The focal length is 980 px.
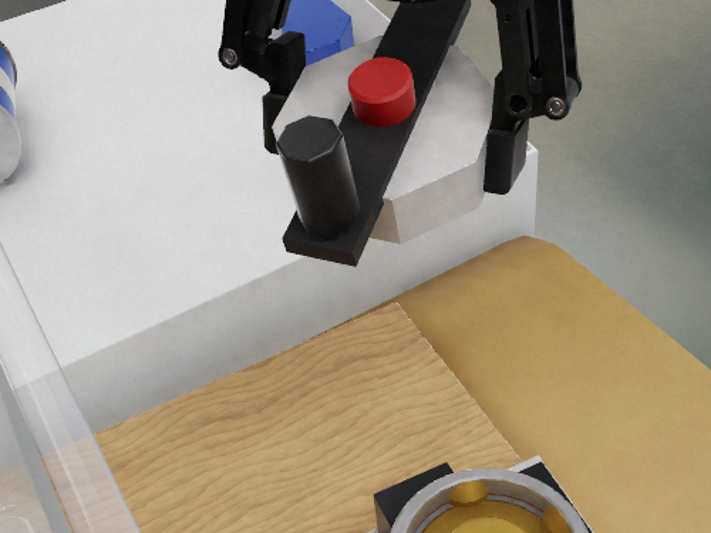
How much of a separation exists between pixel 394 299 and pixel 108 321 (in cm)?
13.7

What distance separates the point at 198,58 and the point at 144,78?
0.033m

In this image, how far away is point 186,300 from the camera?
1.360 feet

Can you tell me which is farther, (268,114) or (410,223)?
(268,114)

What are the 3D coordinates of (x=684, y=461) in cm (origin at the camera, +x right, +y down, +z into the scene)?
(12.9, 7.6, 37.6)

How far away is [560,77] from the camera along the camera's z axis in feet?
0.828

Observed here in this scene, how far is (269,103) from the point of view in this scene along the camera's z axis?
11.41 inches

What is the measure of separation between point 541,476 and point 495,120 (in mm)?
136

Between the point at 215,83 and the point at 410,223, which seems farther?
the point at 215,83

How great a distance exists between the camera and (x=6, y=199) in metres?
0.476

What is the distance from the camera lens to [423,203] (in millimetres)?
266

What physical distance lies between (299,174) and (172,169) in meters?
0.263

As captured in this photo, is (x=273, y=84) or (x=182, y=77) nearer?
(x=273, y=84)

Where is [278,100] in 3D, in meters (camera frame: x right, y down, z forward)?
(-0.023, -0.049, 0.288)

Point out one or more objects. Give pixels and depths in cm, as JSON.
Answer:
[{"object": "octagonal crank lid", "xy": [421, 124], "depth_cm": 27.4}]

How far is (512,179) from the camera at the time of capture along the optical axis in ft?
0.898

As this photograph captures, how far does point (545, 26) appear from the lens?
247 millimetres

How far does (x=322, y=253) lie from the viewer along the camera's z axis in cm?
25.2
